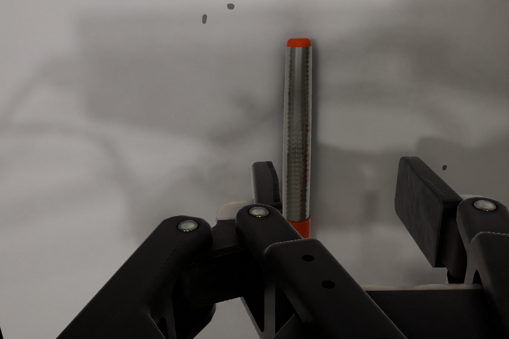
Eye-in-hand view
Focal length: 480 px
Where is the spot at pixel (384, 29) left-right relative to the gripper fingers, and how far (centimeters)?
right 2.5 cm
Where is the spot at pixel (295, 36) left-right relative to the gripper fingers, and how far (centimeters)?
left 1.0 cm
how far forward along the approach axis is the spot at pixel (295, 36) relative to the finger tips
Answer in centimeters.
3.9 cm
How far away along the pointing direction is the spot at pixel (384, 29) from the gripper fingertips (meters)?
0.039 m
